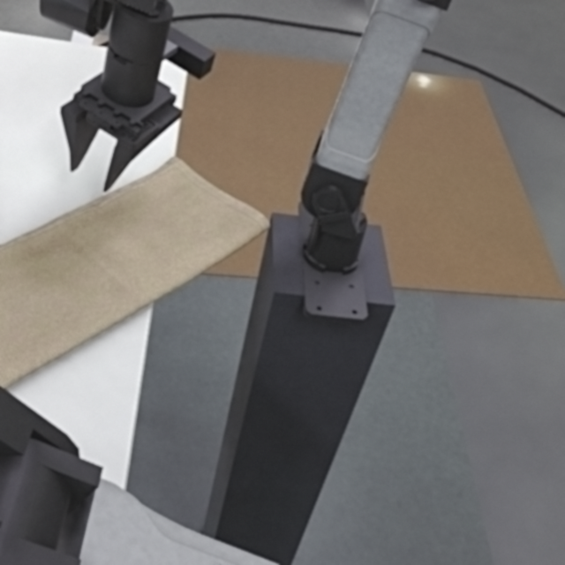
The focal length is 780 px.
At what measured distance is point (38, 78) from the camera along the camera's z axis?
3.536 feet

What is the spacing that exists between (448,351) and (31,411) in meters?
1.649

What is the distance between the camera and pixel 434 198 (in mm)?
2404

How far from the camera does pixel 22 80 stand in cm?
106.6

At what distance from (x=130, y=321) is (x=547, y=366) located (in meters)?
1.448

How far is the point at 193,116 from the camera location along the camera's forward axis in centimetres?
250.2

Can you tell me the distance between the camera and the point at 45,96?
1049 millimetres

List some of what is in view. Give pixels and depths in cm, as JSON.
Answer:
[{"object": "long tan towel", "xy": [171, 242], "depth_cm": 87.2}]

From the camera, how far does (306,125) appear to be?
101.49 inches

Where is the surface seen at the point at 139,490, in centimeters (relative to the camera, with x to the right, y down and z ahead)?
(-28.1, 41.0, 153.0)

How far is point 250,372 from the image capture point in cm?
100.5

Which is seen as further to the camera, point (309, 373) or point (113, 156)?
point (309, 373)

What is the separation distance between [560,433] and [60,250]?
1379mm

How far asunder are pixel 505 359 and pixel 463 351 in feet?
0.354

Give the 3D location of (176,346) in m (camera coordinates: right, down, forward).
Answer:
(-0.248, 0.149, 1.808)

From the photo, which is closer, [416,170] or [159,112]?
[159,112]

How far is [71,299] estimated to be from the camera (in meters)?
0.784

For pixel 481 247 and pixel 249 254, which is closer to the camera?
pixel 249 254
